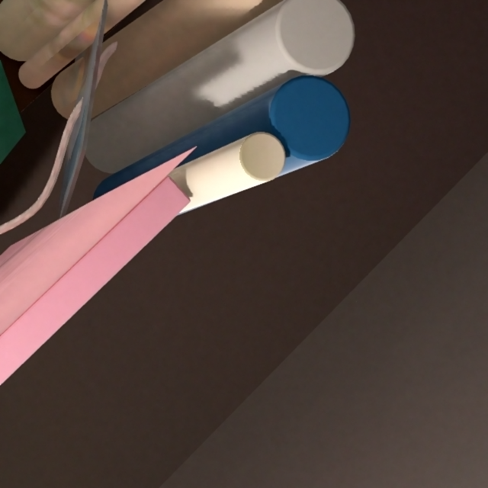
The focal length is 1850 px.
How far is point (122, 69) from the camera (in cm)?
161.3
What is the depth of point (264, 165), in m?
1.265
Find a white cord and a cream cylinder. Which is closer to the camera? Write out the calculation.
White cord: at (13, 223), depth ~ 174.6 cm
Cream cylinder: at (199, 177), depth ~ 135.3 cm
Comparison: 135.3 < 174.6
Closer to the camera: cream cylinder
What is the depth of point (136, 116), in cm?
161.3
